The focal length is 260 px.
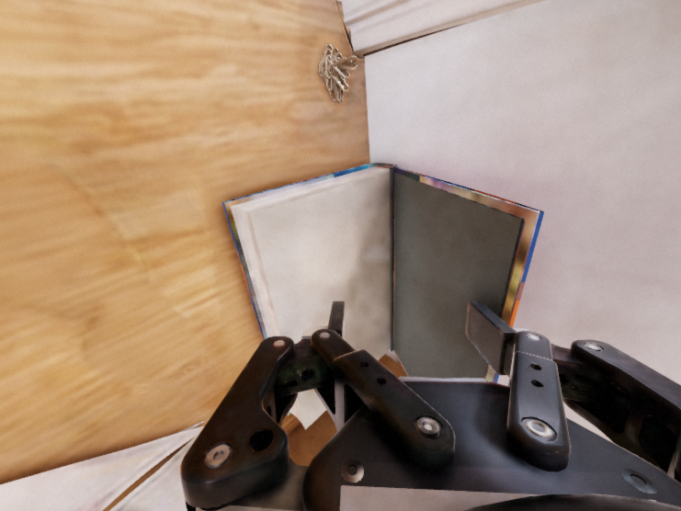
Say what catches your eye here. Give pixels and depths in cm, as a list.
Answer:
- paper clips [332, 74]: 20.8 cm

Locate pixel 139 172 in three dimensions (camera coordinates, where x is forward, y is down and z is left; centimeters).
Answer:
(14.6, -4.6, 11.3)

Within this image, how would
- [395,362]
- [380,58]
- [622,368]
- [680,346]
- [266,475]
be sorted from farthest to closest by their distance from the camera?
[395,362] > [380,58] > [680,346] > [622,368] > [266,475]

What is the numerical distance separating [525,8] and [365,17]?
0.362 ft

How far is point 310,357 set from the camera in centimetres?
10.8

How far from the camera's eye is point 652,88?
0.131 m

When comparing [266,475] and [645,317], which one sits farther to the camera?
[645,317]

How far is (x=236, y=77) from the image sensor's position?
0.547 ft

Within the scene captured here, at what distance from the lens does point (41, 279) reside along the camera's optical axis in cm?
13.1

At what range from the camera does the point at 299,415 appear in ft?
0.877

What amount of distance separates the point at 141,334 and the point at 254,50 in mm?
198

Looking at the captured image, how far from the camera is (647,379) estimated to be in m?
0.084

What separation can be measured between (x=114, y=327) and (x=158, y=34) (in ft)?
0.544

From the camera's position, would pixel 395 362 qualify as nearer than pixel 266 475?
No

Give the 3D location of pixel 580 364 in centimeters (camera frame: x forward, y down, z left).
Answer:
(10.1, 4.1, -9.0)

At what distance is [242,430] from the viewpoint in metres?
0.068

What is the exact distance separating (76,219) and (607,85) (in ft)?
0.937

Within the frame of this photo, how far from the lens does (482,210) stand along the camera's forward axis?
14.3cm
